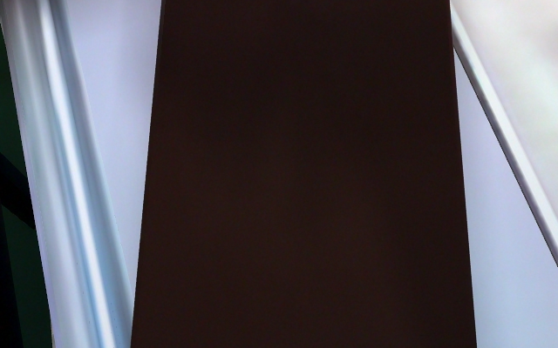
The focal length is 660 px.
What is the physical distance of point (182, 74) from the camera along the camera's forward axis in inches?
6.65

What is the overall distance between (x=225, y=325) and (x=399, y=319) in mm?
38

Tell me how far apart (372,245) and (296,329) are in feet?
0.085

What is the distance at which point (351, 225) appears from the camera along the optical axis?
15.3cm

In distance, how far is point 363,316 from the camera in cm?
14.5

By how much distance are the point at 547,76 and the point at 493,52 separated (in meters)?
0.015

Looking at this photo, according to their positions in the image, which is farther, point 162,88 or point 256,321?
point 162,88

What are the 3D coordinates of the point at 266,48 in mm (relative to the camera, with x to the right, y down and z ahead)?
(-3, -33, 171)

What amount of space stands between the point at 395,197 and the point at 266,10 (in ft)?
0.202

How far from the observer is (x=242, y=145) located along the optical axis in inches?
6.35

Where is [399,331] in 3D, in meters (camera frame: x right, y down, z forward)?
(0.026, 0.034, 0.144)

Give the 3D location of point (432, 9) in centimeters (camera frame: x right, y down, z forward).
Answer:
(4.1, -4.4, 17.5)

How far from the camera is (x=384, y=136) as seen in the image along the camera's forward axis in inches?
6.36

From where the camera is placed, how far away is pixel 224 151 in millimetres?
161

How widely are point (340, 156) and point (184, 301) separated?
0.050 metres

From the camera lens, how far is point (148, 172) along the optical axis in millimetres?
159

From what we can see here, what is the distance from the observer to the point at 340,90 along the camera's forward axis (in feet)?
0.546

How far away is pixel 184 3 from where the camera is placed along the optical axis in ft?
0.581

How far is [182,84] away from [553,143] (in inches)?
3.76

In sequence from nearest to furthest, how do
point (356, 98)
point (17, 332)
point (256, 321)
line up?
point (256, 321)
point (356, 98)
point (17, 332)

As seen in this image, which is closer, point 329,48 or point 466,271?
point 466,271

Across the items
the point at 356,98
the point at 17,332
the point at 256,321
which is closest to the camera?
the point at 256,321

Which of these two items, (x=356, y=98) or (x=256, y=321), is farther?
(x=356, y=98)
